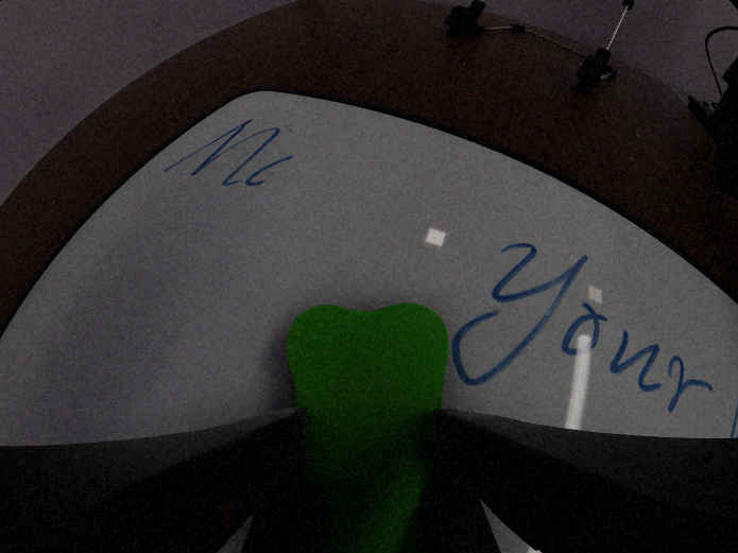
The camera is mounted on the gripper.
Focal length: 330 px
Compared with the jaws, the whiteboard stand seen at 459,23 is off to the right.
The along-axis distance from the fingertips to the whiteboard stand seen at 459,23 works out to 22.3 centimeters.
